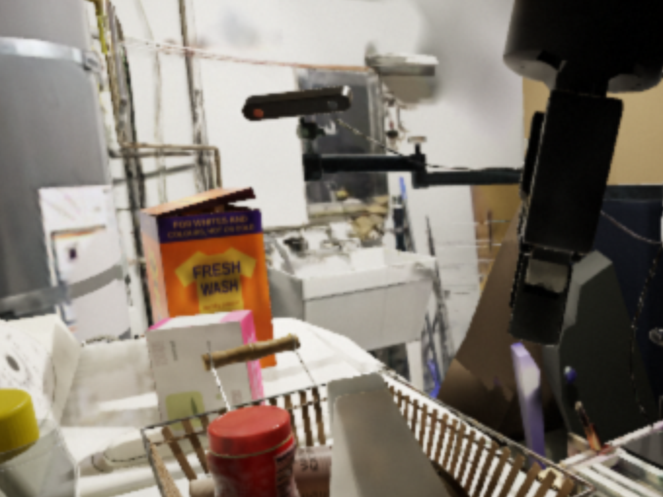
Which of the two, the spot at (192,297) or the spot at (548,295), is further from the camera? The spot at (192,297).
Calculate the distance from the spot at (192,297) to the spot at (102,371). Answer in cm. About 25.9 cm.
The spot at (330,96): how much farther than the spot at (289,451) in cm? About 44.7 cm.
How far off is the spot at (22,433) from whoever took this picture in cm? About 23.5 cm.
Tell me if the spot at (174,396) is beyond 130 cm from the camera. Nope.
